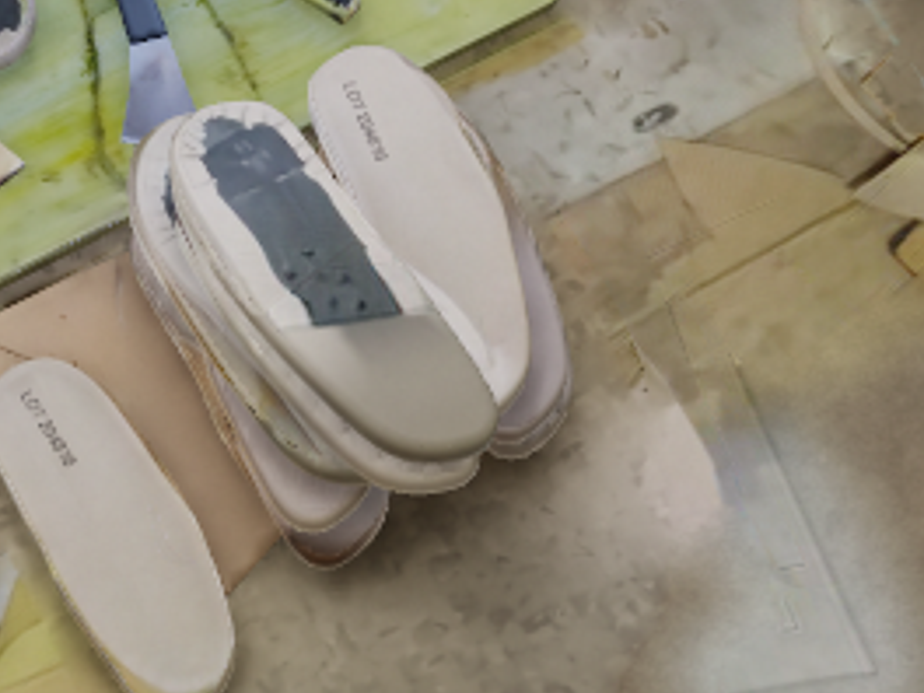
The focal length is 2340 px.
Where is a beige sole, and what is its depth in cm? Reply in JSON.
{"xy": [155, 617], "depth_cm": 141.0}
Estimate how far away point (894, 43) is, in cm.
162.8
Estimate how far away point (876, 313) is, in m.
1.547
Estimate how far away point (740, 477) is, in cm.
149.6
